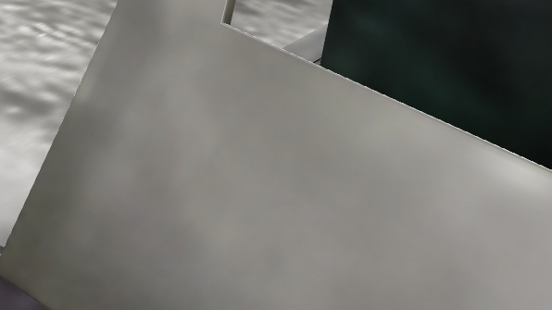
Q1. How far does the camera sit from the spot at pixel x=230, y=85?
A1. 21.2 centimeters

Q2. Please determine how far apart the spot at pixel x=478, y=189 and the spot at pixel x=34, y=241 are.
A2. 10.9 centimeters

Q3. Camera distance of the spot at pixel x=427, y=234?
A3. 18.7 centimeters

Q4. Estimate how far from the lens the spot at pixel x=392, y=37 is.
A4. 32.4 centimeters

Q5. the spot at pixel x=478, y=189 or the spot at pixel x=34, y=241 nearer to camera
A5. the spot at pixel x=478, y=189

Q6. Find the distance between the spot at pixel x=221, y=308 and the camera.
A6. 20.4 centimeters

